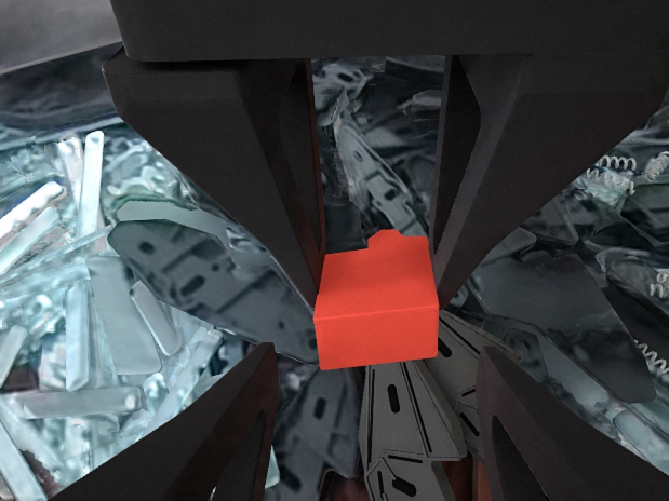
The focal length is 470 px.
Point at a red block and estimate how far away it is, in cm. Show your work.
Position in the image: (364, 319)
Endpoints: (315, 304), (435, 290)
Size in pixels = √((435 - 315)² + (304 - 290)²) = 121 px
Real size ≈ 2.9 cm
Depth = focal length · real size / size in pixels = 470 · 2.9 / 121 = 11.3 cm
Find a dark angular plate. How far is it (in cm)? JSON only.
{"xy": [598, 330], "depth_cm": 21.1}
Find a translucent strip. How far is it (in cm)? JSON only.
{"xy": [31, 406], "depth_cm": 23.1}
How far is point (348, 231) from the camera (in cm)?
22.3
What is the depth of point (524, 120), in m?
0.063
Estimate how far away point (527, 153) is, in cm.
6.9
